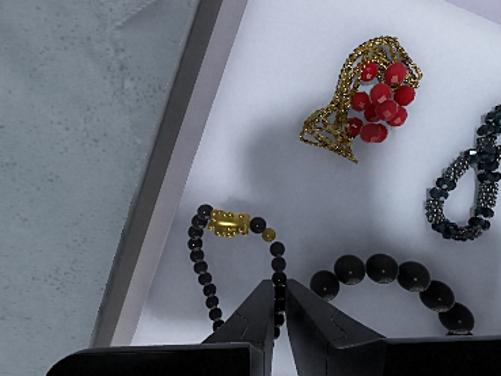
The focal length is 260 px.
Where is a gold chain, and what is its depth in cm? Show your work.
Position in the image: (383, 106)
Edges: (337, 81), (402, 124)
Span in pixels = √((402 − 337)² + (124 − 81)²) = 78 px
Physical span ≈ 3.5 cm
Distance = focal length × physical span / span in pixels = 260 × 3.5 / 78 = 11.7 cm
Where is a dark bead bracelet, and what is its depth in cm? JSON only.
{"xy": [485, 147], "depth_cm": 11.4}
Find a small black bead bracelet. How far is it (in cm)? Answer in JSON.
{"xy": [223, 226], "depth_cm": 9.4}
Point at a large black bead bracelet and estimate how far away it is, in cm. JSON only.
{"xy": [450, 314], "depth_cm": 12.7}
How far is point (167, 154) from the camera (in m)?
0.11
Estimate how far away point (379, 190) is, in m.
0.13
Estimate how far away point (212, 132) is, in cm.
13.0
